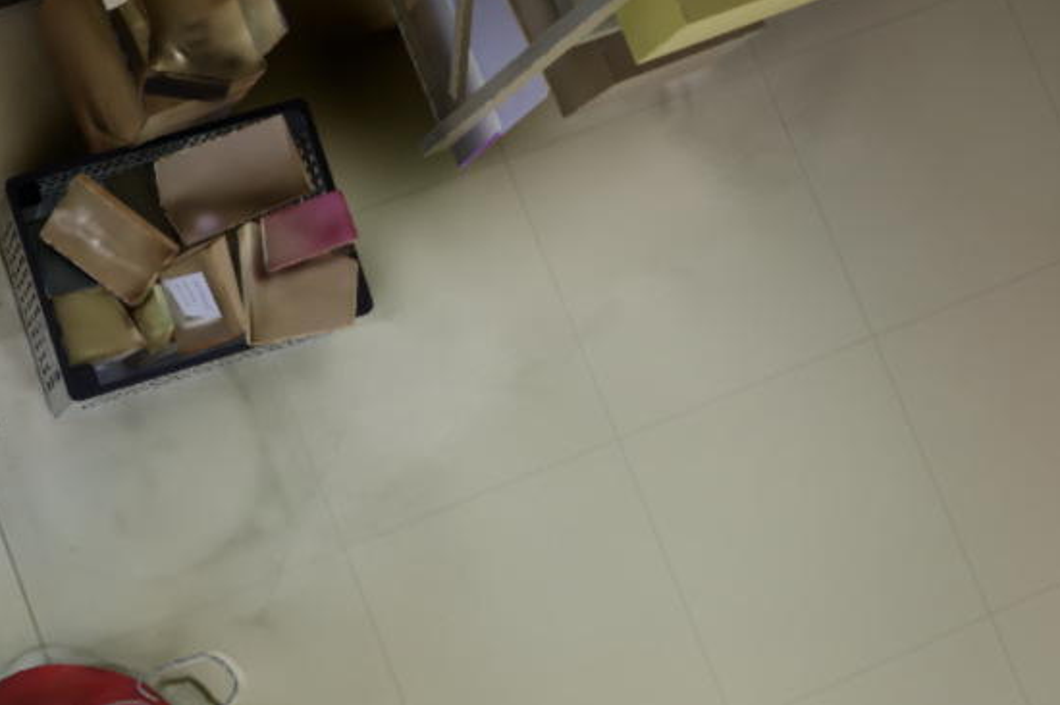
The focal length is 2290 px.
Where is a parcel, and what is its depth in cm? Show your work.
Position in the image: (297, 287)
Edge pixels: (243, 284), (356, 275)
Span in the image = sqrt((356 - 243)^2 + (284 - 275)^2) = 113 px
Physical span ≈ 17.0 cm
Depth = focal length * physical span / span in the image = 2290 * 17.0 / 113 = 344.5 cm
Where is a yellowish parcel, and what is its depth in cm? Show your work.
Position in the image: (103, 320)
Edge pixels: (87, 289), (109, 362)
Span in the image = sqrt((109 - 87)^2 + (362 - 289)^2) = 76 px
Physical span ≈ 11.9 cm
Depth = focal length * physical span / span in the image = 2290 * 11.9 / 76 = 358.6 cm
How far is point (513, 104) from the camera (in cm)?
359.9
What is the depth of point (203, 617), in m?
3.61
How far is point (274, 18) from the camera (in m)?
3.19
